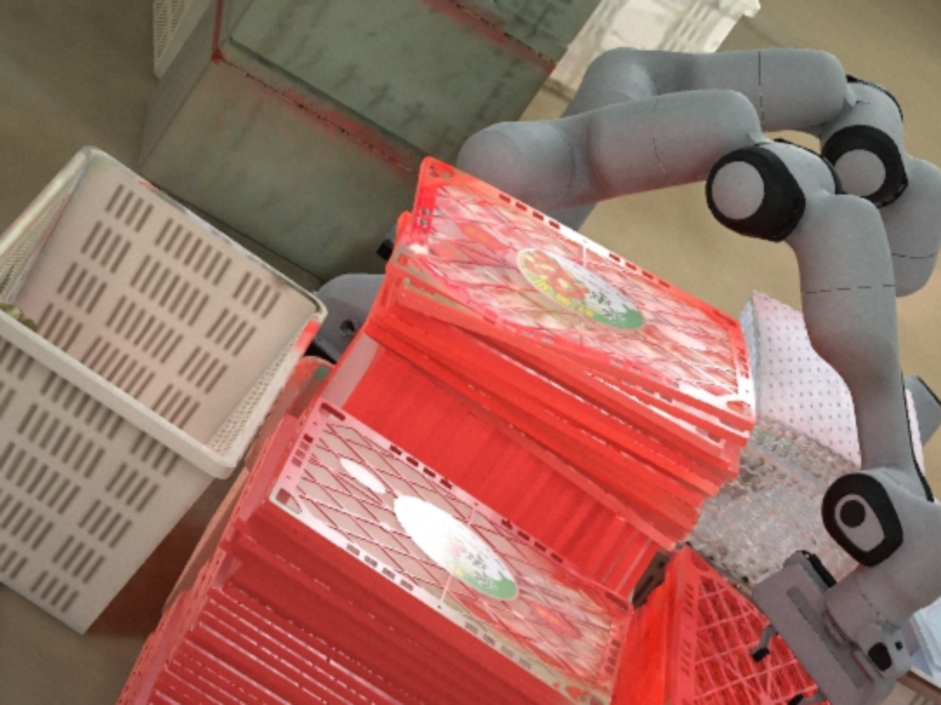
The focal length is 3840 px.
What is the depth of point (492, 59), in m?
5.233
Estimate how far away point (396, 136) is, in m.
5.282
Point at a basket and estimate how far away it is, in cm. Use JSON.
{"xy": [117, 318], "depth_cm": 454.6}
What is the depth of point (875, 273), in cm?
444.4
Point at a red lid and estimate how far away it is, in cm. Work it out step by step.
Pixel: (643, 332)
Edges: (413, 211), (754, 398)
Size in the image = √((754 − 413)² + (398 − 211)²) = 389 px
Real size ≈ 42.8 cm
Distance = focal length × real size ÷ size in the image = 3840 × 42.8 ÷ 389 = 422.5 cm
